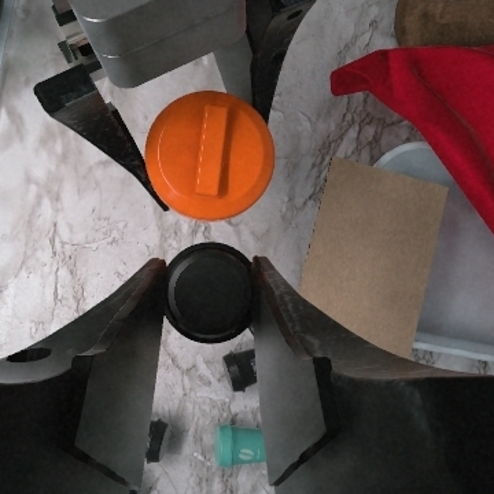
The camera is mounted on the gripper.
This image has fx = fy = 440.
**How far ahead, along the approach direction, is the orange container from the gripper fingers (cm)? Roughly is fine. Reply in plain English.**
In the gripper's forward direction, the gap from the tips to the orange container measures 7 cm.

